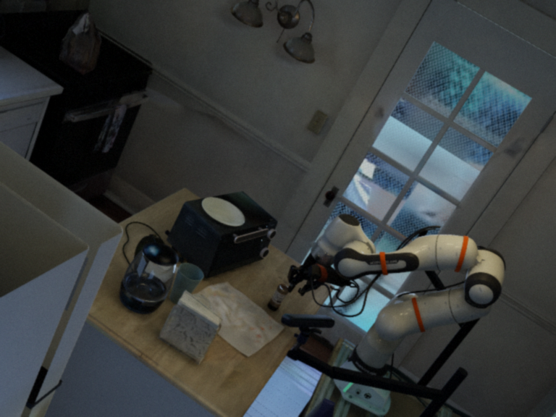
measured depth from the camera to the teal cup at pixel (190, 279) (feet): 7
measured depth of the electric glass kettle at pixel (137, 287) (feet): 7
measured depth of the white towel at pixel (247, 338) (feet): 7
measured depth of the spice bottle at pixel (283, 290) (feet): 8
